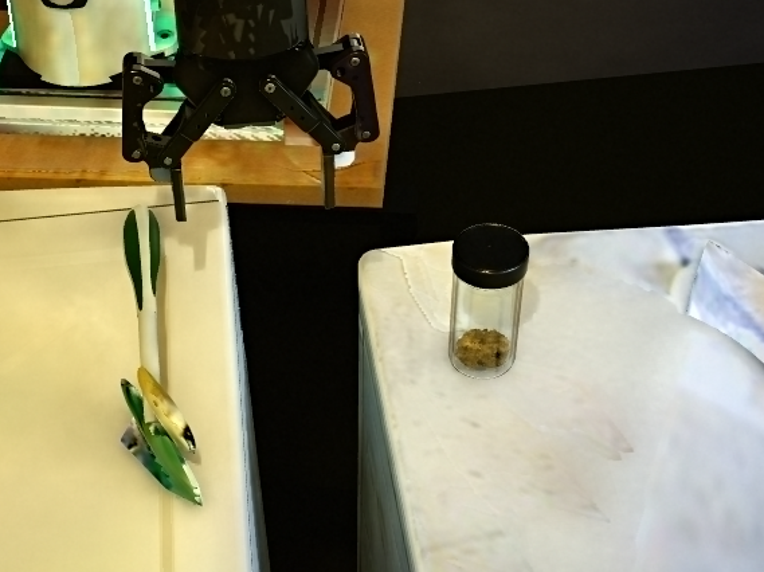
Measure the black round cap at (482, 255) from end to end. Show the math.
Physical size ≈ 4.9 cm
Endpoints: (452, 255), (528, 255)
Size in the image = 528 - 452 = 76 px
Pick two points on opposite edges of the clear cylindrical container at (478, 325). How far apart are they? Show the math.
Physical size ≈ 4.6 cm
Endpoints: (449, 323), (518, 329)
Size in the image = sqrt((518 - 449)^2 + (329 - 323)^2) = 69 px
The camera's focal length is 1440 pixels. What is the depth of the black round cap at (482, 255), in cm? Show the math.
Depth = focal length * physical size / size in the image = 1440 * 4.9 / 76 = 92.8 cm
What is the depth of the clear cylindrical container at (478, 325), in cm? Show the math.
Depth = focal length * physical size / size in the image = 1440 * 4.6 / 69 = 96.0 cm
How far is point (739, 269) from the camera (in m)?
1.065
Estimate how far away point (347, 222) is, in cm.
244.0
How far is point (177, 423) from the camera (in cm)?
83.3
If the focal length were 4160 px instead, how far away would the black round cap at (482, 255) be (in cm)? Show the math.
Depth = focal length * physical size / size in the image = 4160 * 4.9 / 76 = 268.2 cm
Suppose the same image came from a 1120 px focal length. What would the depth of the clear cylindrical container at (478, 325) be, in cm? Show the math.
Depth = focal length * physical size / size in the image = 1120 * 4.6 / 69 = 74.7 cm
